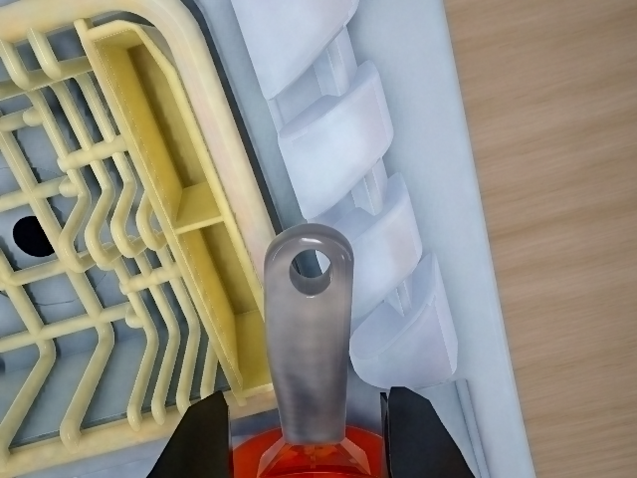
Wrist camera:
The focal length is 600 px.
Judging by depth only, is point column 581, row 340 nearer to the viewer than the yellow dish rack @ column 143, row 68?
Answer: No
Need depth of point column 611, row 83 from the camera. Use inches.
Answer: 9.5 inches
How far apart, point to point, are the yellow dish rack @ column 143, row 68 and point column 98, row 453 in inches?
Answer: 4.9 inches
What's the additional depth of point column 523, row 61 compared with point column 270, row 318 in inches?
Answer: 3.8 inches
